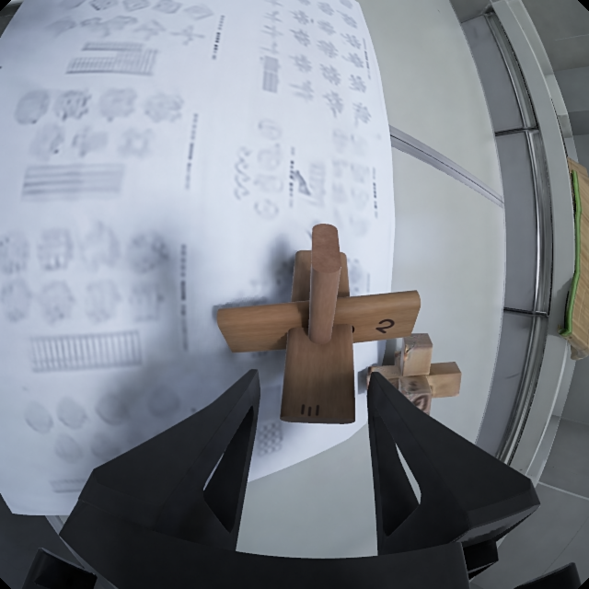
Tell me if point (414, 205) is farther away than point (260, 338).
Yep.
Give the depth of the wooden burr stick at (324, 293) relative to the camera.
9.3 centimeters.
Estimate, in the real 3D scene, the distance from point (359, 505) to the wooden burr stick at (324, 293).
26.4 centimeters.
